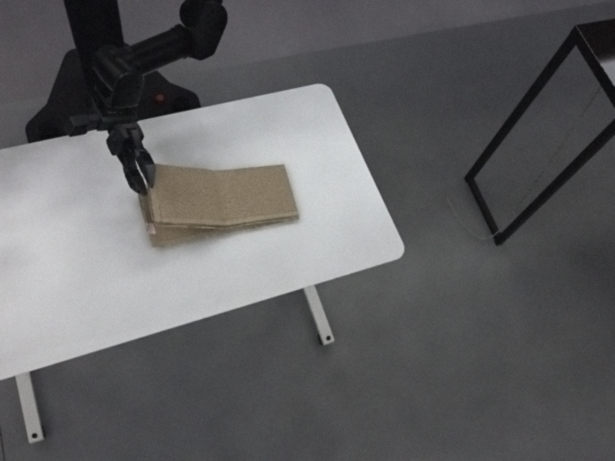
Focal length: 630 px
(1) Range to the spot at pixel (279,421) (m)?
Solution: 2.19 metres.
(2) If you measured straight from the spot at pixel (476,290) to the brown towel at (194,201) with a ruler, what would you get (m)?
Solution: 1.40 metres.
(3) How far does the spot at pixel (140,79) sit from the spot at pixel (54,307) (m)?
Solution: 0.57 metres.
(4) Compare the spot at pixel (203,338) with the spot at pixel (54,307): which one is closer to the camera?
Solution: The spot at pixel (54,307).
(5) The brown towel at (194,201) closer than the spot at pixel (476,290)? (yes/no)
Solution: Yes.
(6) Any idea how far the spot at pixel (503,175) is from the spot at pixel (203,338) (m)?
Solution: 1.49 metres.
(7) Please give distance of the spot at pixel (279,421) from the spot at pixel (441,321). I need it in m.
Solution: 0.74 metres.
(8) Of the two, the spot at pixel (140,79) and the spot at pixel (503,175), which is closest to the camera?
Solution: The spot at pixel (140,79).
